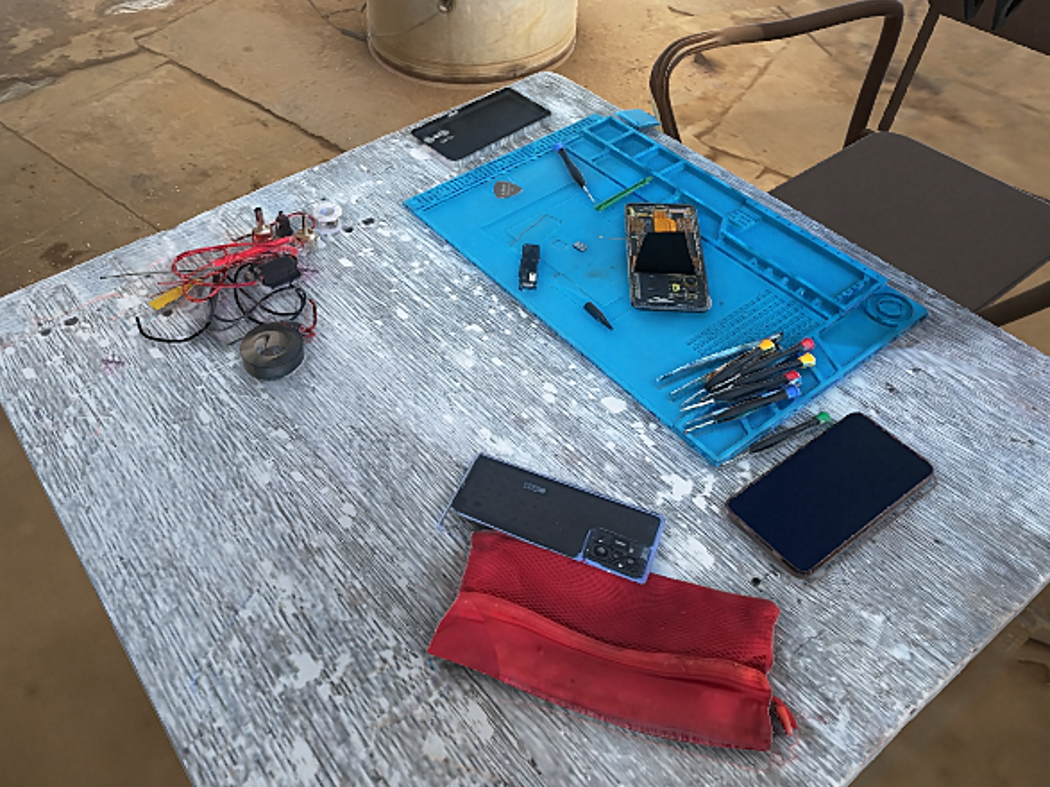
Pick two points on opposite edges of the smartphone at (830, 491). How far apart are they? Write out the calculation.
Real span ≈ 8.4 cm
Edge pixels: (797, 450), (864, 534)
Span in pixels = √((864 - 797)² + (534 - 450)²) = 107 px
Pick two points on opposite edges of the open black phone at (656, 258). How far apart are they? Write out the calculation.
Real span ≈ 8.1 cm
Edge pixels: (628, 263), (702, 251)
Span in pixels = √((702 - 628)² + (263 - 251)²) = 75 px
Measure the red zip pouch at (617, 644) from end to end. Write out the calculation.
Real span ≈ 22.1 cm
Edge pixels: (452, 603), (768, 682)
Span in pixels = √((768 - 452)² + (682 - 603)²) = 326 px
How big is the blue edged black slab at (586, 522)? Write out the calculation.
Real span ≈ 16.1 cm
Edge pixels: (465, 478), (656, 548)
Span in pixels = √((656 - 465)² + (548 - 478)²) = 203 px
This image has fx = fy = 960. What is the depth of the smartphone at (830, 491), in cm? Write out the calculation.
Depth = focal length · real span / span in pixels = 960 · 8.4 / 107 = 75.4 cm
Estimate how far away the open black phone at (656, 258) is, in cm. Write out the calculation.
Depth = focal length · real span / span in pixels = 960 · 8.1 / 75 = 103.7 cm
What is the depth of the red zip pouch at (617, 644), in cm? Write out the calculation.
Depth = focal length · real span / span in pixels = 960 · 22.1 / 326 = 65.1 cm
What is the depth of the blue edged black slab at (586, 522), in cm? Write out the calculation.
Depth = focal length · real span / span in pixels = 960 · 16.1 / 203 = 76.1 cm
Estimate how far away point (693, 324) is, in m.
0.932
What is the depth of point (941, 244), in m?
1.371
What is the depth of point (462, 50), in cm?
252.8
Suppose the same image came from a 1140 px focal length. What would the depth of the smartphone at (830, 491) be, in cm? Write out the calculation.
Depth = focal length · real span / span in pixels = 1140 · 8.4 / 107 = 89.5 cm
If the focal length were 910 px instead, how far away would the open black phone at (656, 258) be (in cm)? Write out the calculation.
Depth = focal length · real span / span in pixels = 910 · 8.1 / 75 = 98.3 cm
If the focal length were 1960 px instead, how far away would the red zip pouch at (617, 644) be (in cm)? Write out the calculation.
Depth = focal length · real span / span in pixels = 1960 · 22.1 / 326 = 132.9 cm
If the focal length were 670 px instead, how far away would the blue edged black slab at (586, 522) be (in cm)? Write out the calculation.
Depth = focal length · real span / span in pixels = 670 · 16.1 / 203 = 53.1 cm
